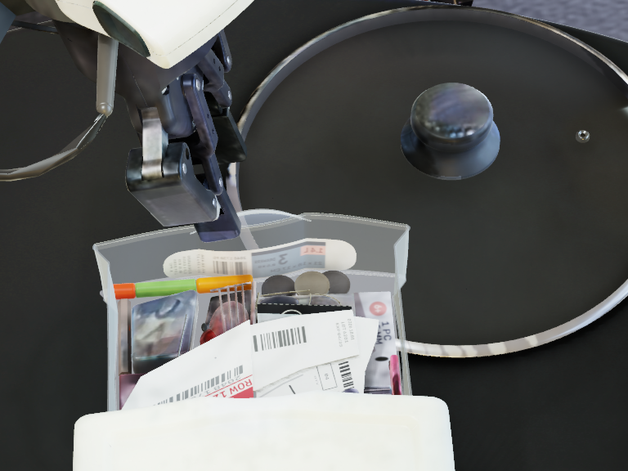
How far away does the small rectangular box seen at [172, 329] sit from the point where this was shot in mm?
1140 millimetres.
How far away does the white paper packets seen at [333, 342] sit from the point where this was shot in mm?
1127 millimetres.
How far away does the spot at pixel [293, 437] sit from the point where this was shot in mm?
1058 millimetres.
